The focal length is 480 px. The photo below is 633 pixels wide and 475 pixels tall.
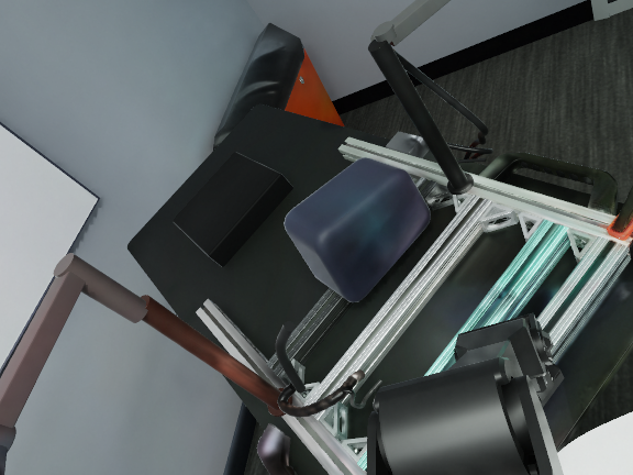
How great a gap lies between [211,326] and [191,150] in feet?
3.284

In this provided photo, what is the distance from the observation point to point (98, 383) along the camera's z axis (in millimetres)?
1294

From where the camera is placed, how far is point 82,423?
1.238 metres

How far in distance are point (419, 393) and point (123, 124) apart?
151.9 cm

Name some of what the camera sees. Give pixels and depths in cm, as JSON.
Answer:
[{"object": "dark blue case", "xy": [367, 233], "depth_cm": 72.4}, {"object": "thin black rod", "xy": [434, 88], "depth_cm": 73.8}]

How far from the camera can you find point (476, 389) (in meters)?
0.221

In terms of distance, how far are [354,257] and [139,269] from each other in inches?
37.94

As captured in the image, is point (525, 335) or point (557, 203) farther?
point (557, 203)

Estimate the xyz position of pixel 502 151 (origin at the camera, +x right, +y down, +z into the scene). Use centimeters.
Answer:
(74.4, -34.5, 191.4)

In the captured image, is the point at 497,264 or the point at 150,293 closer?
the point at 497,264

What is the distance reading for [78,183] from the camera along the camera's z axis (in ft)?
4.382

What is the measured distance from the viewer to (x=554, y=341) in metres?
0.583

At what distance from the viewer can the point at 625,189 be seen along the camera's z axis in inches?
60.66

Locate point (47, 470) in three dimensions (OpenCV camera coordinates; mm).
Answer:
(-644, 557, 1146)

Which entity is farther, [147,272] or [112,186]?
[112,186]

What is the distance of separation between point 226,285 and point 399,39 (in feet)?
2.095

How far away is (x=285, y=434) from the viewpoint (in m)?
0.722

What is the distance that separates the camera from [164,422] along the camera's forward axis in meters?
1.446
